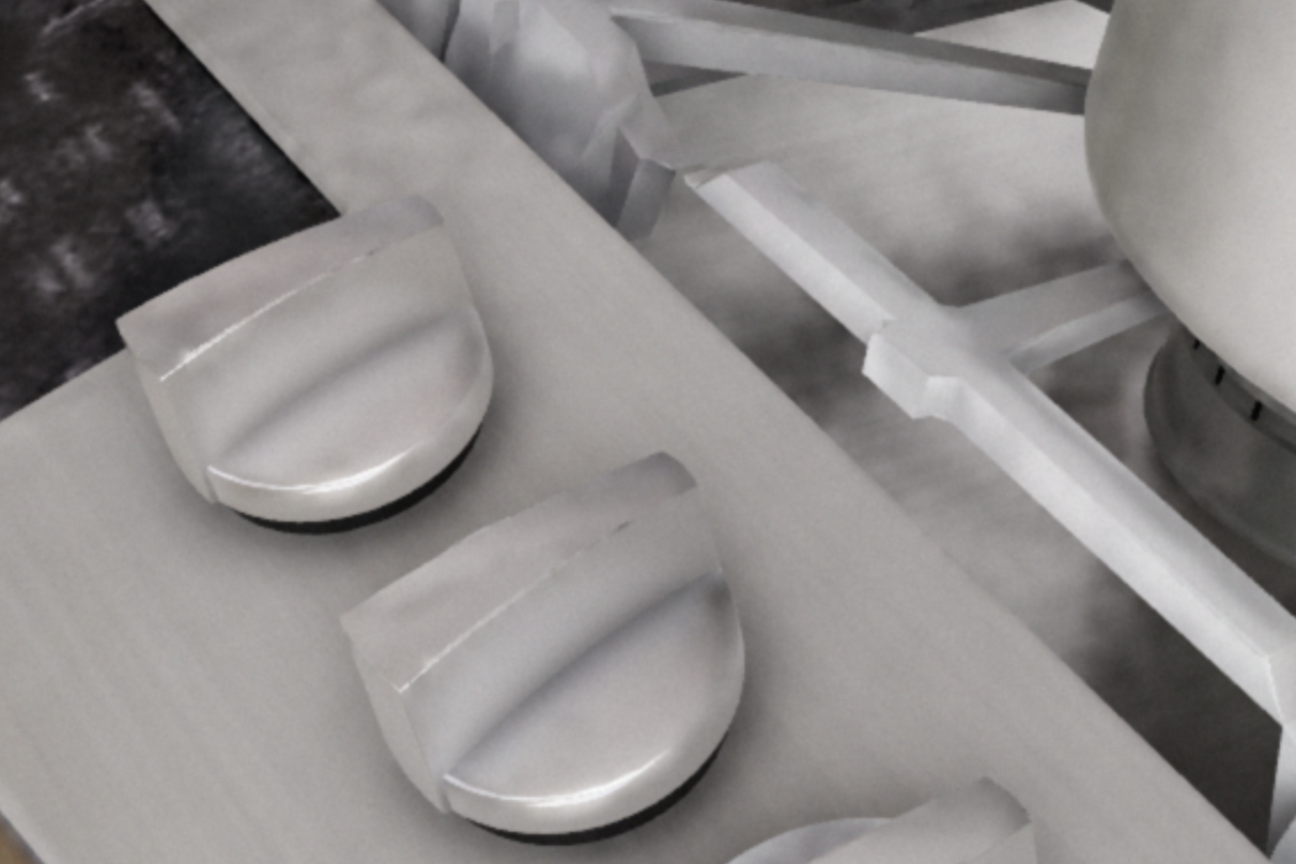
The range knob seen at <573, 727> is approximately five centimetres in width.
